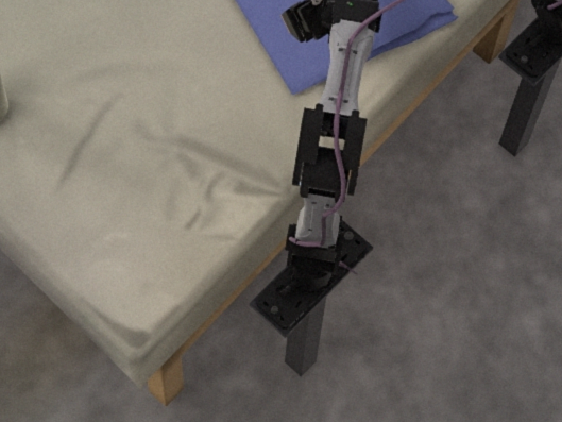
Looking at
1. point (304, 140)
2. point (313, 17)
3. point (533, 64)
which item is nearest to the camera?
point (304, 140)

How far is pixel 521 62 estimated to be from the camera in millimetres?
3028

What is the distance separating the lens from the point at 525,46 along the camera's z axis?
3039 mm

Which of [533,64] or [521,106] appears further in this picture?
[521,106]

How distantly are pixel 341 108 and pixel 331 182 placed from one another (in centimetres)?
10.6

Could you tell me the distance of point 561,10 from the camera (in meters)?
2.932

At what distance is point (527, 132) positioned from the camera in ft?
11.247

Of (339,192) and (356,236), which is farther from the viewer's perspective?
(356,236)

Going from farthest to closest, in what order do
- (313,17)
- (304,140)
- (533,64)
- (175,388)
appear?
(175,388) → (533,64) → (313,17) → (304,140)

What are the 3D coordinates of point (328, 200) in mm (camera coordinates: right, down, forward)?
(69, -15, 2581)

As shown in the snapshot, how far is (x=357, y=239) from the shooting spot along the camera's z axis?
2903 mm

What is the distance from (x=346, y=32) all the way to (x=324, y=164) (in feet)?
0.686

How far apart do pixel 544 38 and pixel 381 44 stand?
279mm

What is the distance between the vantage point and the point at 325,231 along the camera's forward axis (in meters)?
2.652

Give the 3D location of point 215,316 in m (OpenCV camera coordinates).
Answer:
(-0.114, 0.183, 3.107)

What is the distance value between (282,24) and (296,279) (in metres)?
0.470

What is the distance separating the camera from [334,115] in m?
2.500

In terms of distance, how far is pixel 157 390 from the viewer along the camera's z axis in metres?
3.248

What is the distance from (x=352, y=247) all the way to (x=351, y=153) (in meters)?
0.424

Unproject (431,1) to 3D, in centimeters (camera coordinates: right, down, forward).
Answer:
(26.1, -36.1, 306.5)

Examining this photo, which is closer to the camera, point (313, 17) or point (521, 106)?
point (313, 17)

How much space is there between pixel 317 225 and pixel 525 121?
82.0 cm

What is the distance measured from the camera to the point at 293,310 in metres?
2.856
